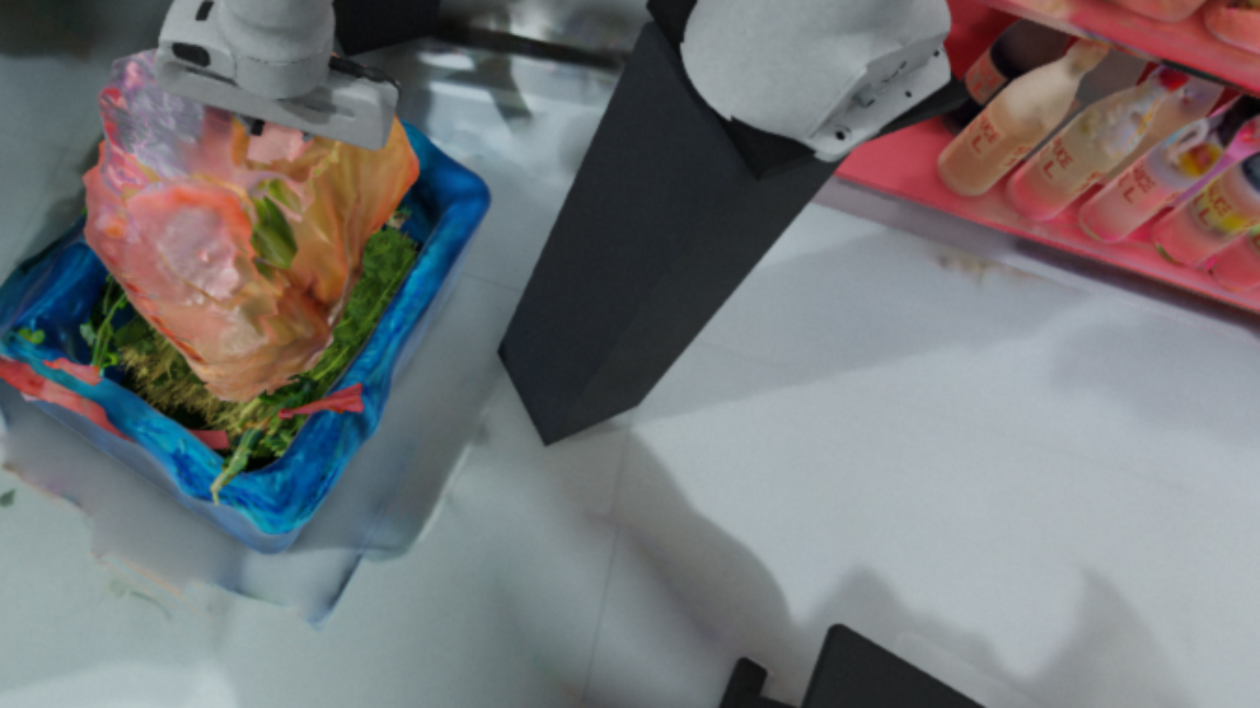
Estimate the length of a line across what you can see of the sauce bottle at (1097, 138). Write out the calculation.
Physical size ≈ 7.7 cm
Endpoints: (1078, 115), (1118, 162)
Size in the image = √((1118 - 1078)² + (162 - 115)²) = 62 px
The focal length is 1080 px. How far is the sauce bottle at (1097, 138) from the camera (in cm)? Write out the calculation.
Depth = focal length × physical size / size in the image = 1080 × 7.7 / 62 = 134.1 cm
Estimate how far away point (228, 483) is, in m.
1.050
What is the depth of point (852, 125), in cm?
80.8
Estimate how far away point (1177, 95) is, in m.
1.437
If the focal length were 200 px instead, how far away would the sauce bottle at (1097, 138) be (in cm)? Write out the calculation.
Depth = focal length × physical size / size in the image = 200 × 7.7 / 62 = 24.8 cm
